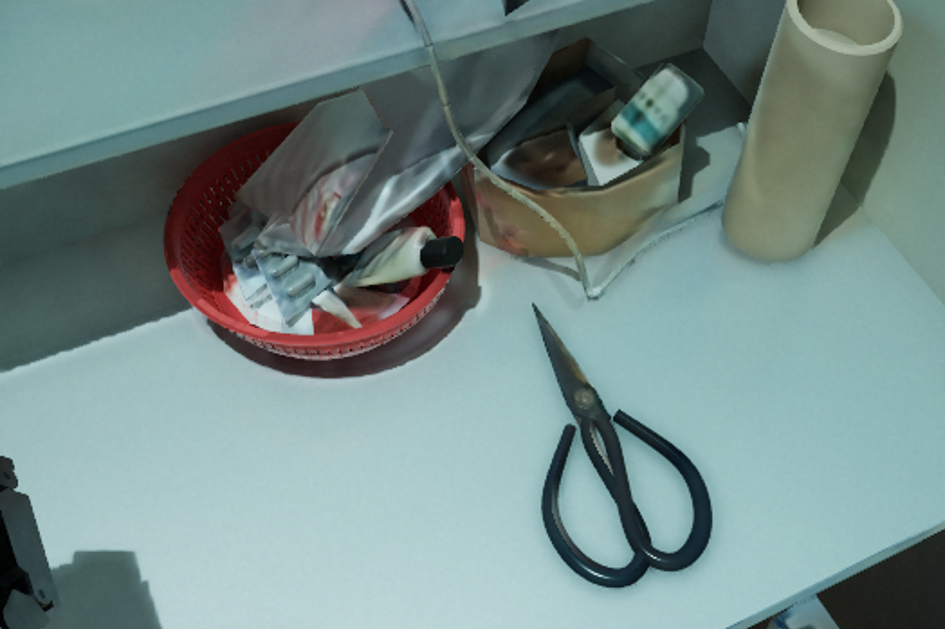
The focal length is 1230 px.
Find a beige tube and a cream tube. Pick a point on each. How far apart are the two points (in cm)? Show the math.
Beige tube: at (855, 20), depth ≈ 72.0 cm
Cream tube: at (381, 256), depth ≈ 73.4 cm
Gap across the image ≈ 31.2 cm
Depth gap = 73.4 - 72.0 = 1.4 cm
Total distance = sqrt(gap across the image^2 + depth gap^2) = sqrt(31.2^2 + 1.4^2) = 31.2 cm
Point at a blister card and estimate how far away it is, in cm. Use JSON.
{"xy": [291, 273], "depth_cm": 72.7}
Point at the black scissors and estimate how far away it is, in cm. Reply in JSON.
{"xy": [587, 419], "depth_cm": 72.2}
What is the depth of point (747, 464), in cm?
72.1
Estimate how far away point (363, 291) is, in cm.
74.2
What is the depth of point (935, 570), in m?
1.580
